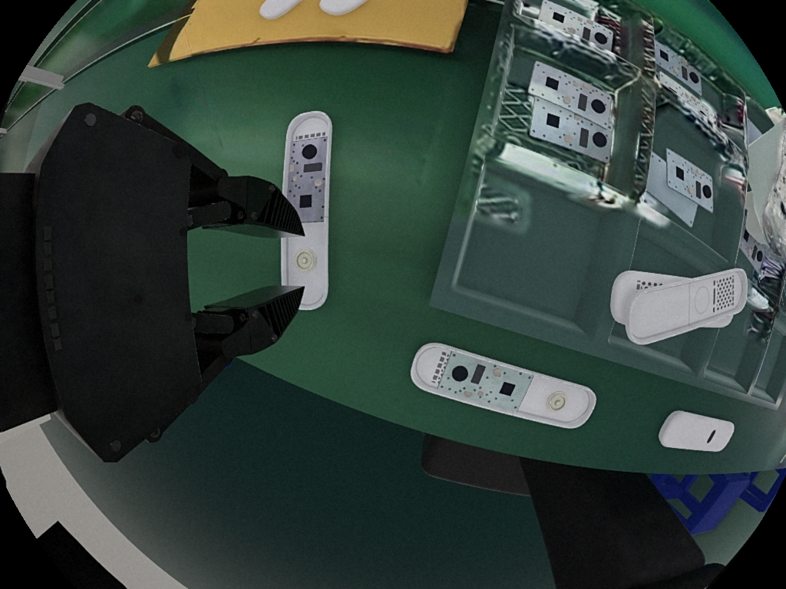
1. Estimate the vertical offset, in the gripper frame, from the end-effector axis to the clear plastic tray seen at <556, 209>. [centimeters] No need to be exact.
4 cm up.
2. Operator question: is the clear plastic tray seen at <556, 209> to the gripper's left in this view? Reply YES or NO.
NO.
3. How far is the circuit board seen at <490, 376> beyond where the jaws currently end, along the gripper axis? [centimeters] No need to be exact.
3 cm.
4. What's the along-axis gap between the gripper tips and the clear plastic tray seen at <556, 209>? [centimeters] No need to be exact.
3 cm.
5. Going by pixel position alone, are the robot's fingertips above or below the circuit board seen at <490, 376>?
Above.
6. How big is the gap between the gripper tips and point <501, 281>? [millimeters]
142 mm.
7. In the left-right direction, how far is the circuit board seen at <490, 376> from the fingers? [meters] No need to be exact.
0.14 m right.
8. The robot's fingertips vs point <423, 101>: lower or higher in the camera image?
Lower.
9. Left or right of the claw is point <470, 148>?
Right.
